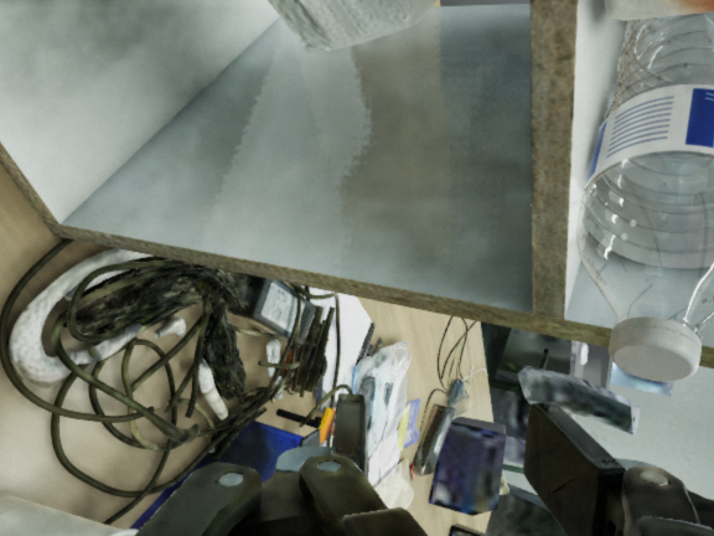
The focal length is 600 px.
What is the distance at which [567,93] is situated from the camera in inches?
6.91

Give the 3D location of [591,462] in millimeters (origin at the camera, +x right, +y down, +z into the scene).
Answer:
(50, 42, 131)

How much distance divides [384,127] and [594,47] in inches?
7.37

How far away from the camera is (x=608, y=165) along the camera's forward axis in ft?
0.72

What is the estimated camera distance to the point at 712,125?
0.20 meters

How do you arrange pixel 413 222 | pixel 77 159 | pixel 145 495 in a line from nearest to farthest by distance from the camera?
pixel 413 222, pixel 77 159, pixel 145 495

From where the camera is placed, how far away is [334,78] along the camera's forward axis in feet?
1.42

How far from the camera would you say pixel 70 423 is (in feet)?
1.39

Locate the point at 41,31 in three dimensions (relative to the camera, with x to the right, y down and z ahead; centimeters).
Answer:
(-18.0, -13.5, 34.1)

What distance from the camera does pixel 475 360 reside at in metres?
1.50

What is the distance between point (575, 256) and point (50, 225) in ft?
1.02

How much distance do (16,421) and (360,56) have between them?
344 millimetres

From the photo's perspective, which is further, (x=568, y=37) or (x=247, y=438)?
(x=247, y=438)

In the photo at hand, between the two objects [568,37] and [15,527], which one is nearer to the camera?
[568,37]

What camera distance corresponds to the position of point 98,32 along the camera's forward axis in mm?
375

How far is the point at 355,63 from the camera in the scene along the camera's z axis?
1.451 feet

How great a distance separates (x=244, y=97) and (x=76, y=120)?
0.395 ft
